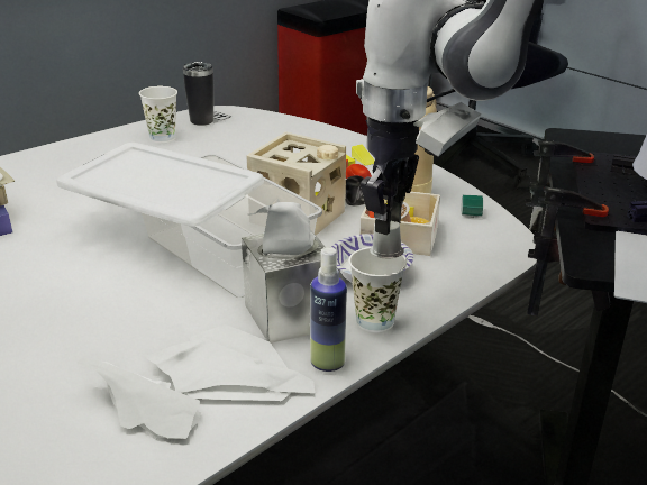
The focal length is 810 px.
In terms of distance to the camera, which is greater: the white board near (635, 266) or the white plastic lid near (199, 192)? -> The white plastic lid is farther.
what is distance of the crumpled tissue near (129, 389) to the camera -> 1.09 m or so.
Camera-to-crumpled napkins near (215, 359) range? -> Its depth is about 1.18 m.
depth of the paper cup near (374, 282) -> The camera is 1.21 m from the paper cup near (374, 282).
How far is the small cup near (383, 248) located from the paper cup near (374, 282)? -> Roughly 0.05 m.
